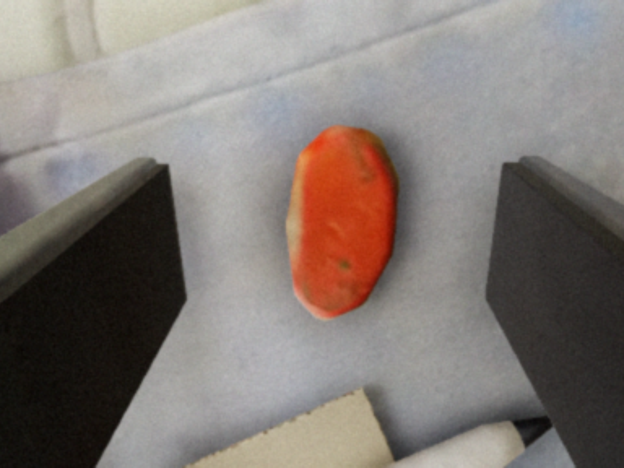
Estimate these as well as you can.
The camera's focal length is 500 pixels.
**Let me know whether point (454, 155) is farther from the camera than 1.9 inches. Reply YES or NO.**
YES.

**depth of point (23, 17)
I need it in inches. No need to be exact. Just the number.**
4

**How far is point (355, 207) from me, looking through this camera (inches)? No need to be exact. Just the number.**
4

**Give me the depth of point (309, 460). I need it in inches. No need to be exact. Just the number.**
5

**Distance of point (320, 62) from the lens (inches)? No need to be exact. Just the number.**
4

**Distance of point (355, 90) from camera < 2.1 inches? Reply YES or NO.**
NO.

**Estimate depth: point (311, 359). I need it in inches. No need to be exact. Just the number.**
5

